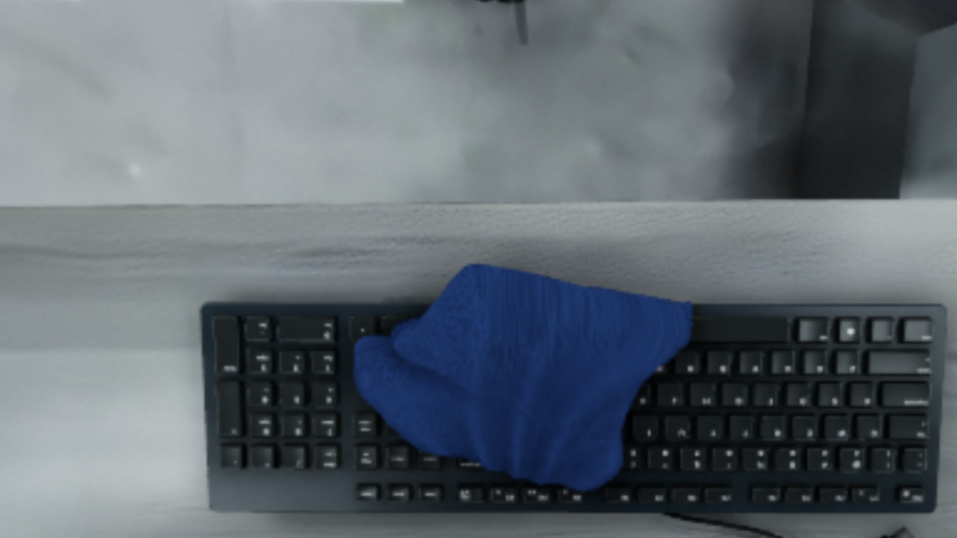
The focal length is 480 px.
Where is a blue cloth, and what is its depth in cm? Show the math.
Pixel: (554, 394)
Endpoints: (353, 344), (634, 397)
Size in pixels = sqrt((634 - 353)^2 + (397 - 344)^2) = 286 px
True size ≈ 16.0 cm
Depth = focal length * true size / size in pixels = 480 * 16.0 / 286 = 26.9 cm
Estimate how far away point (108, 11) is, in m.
0.925
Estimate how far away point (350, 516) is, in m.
0.328
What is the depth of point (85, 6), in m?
0.923
